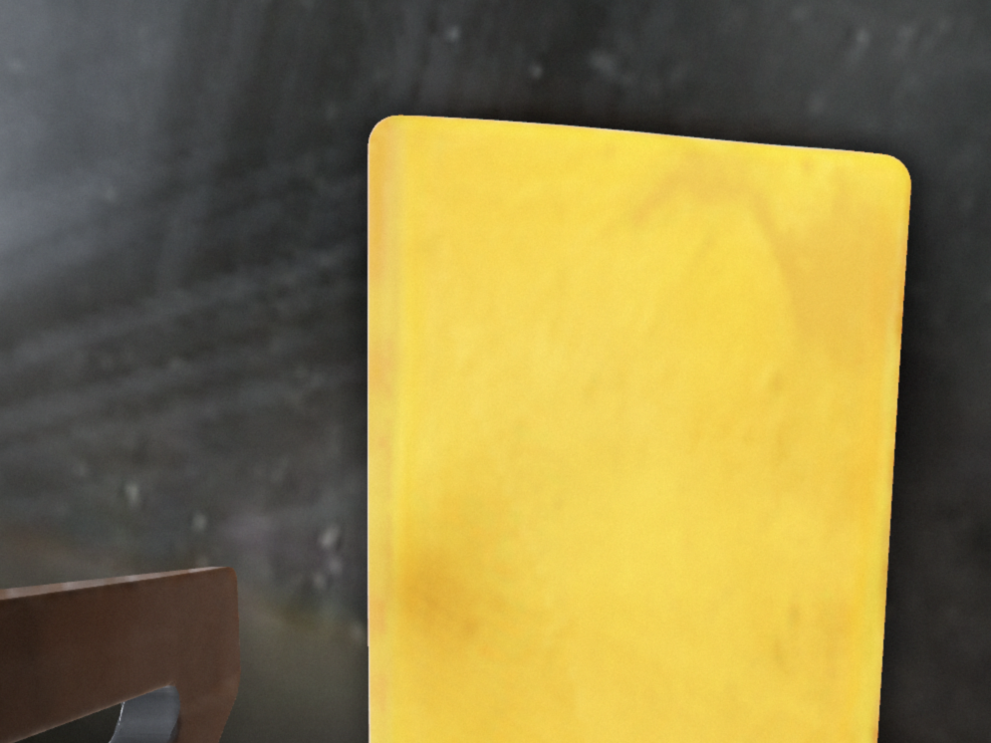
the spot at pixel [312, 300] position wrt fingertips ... 0.047 metres to the left / 0.031 metres up / 0.040 metres forward
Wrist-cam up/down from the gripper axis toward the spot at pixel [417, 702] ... Down
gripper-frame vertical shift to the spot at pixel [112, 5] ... 0.075 metres up
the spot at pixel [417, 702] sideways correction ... 0.028 metres to the left
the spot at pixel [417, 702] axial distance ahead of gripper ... 0.020 metres
